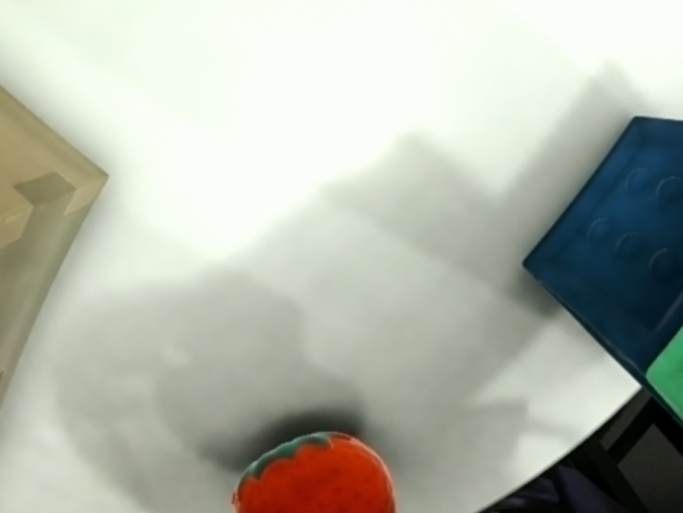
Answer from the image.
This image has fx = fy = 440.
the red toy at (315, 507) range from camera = 89 millimeters
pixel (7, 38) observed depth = 82 millimeters
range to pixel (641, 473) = 1259 millimeters
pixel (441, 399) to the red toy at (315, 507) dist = 51 millimeters
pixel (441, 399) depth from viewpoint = 124 millimeters
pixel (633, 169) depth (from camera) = 93 millimeters
